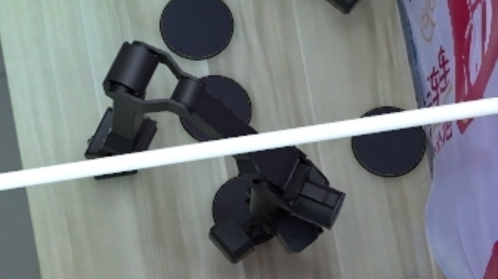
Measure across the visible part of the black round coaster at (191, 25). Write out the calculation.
True span ~ 11.1 cm
Edges: (159, 25), (233, 25)
Span in pixels = 233 - 159 = 74 px
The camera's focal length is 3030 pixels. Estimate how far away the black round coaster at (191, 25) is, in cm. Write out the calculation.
Depth = focal length * true span / span in pixels = 3030 * 11.1 / 74 = 454.5 cm
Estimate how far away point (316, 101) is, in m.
4.55
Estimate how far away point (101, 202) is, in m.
4.50
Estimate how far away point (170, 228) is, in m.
4.49
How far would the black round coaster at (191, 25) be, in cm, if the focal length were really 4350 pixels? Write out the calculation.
Depth = focal length * true span / span in pixels = 4350 * 11.1 / 74 = 652.5 cm
